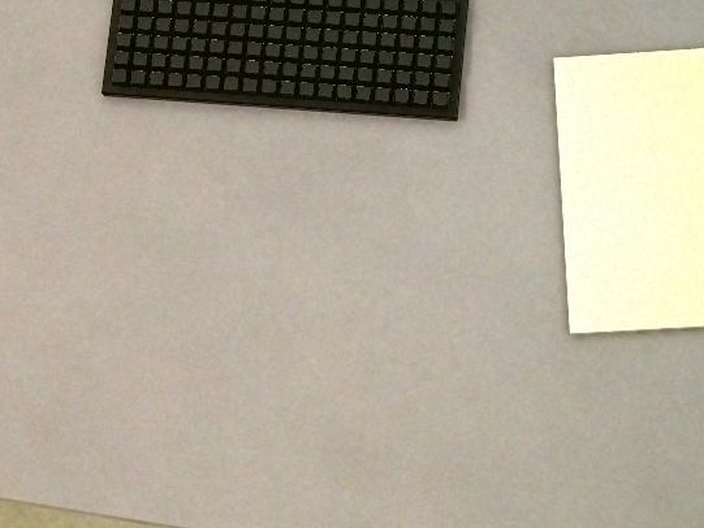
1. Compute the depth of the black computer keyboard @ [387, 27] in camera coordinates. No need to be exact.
2.8 metres.
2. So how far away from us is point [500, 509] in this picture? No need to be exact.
2.7 metres.
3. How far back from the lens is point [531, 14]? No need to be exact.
2.9 metres.
